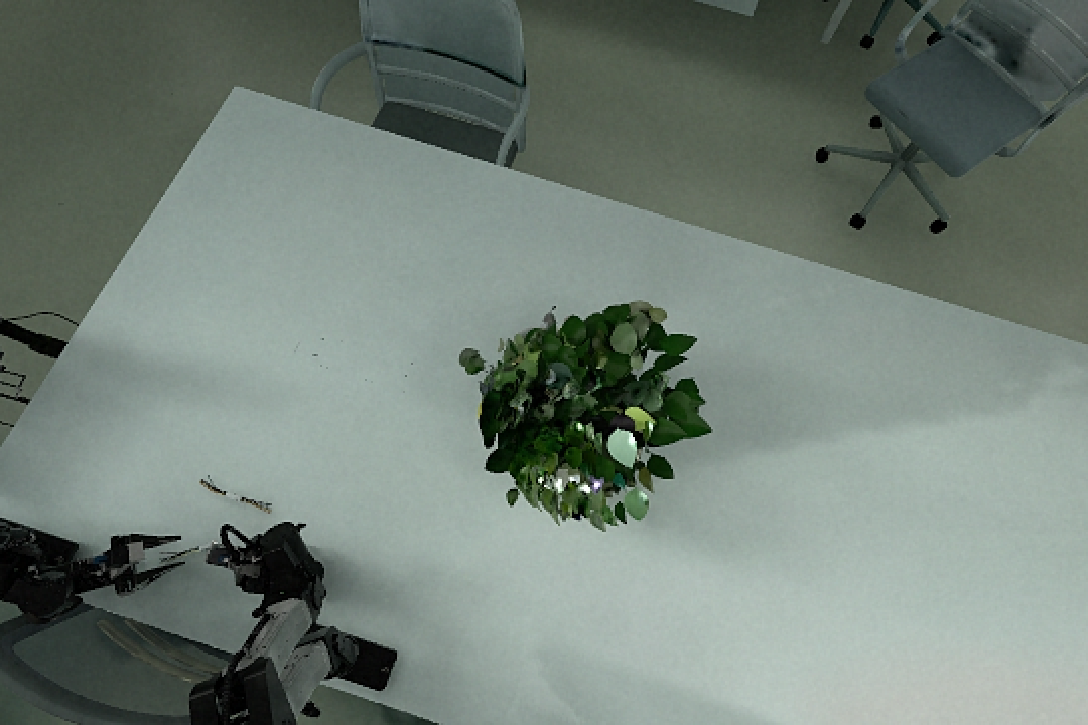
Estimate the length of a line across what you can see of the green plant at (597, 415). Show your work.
True size ≈ 39.6 cm
Edge pixels: (481, 431), (705, 402)
Apparent size = √((705 − 481)² + (431 − 402)²) = 226 px
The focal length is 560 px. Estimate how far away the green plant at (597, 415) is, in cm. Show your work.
Distance from the camera = focal length × true size / apparent size = 560 × 39.6 / 226 = 98.1 cm
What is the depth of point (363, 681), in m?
1.031
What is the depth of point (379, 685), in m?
1.031
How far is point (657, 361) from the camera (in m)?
1.029
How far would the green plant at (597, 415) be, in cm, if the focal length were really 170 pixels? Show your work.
Distance from the camera = focal length × true size / apparent size = 170 × 39.6 / 226 = 29.8 cm
